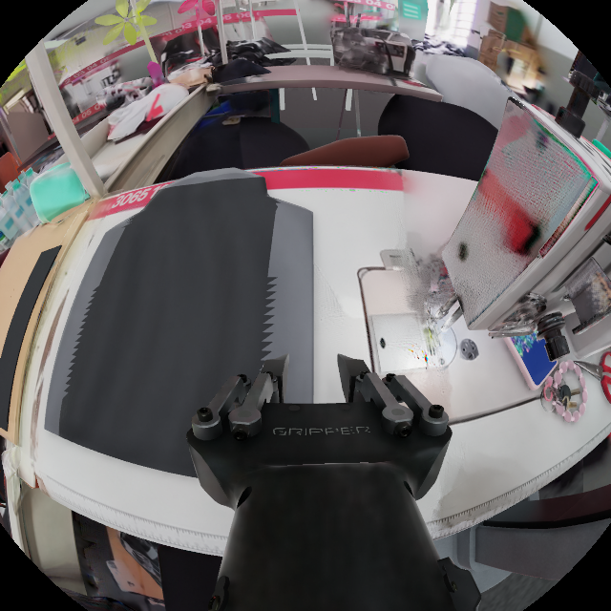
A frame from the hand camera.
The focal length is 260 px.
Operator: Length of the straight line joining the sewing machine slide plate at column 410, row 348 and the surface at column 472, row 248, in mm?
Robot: approx. 133 mm
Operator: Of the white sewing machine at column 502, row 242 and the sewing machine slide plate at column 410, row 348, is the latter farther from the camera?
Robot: yes
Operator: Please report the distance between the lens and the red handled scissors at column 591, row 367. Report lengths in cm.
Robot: approx. 20.8 cm
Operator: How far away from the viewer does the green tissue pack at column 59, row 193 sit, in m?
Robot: approx. 0.334 m
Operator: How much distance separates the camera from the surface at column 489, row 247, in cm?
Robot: approx. 11.6 cm
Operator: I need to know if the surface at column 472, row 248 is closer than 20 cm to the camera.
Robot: yes
